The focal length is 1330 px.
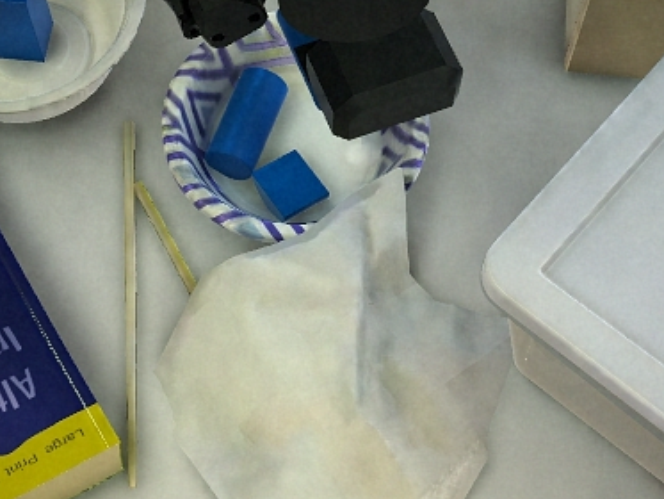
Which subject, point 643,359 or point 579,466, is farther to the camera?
point 579,466

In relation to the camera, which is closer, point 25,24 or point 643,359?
point 643,359

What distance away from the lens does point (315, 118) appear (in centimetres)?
78.4

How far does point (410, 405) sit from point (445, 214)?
125 millimetres

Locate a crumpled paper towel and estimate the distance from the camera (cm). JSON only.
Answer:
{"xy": [269, 389], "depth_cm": 68.4}

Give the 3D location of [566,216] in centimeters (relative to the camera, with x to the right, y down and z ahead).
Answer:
(10.9, -1.5, 61.9)

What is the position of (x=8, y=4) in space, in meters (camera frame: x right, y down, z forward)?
(-0.182, -0.138, 0.743)

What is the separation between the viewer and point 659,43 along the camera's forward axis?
0.768 m

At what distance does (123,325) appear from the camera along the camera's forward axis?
2.382ft

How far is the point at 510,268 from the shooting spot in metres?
0.607

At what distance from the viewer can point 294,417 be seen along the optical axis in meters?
0.681

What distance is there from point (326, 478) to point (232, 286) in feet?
0.365

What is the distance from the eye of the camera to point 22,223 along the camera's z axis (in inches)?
29.60

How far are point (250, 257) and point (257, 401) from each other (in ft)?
0.250

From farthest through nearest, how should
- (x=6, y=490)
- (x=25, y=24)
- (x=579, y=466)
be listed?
1. (x=25, y=24)
2. (x=579, y=466)
3. (x=6, y=490)

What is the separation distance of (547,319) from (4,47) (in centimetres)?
37.7

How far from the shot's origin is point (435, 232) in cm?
75.5

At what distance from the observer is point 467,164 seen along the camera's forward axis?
774mm

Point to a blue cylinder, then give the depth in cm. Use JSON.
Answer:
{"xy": [242, 152], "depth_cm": 74.1}
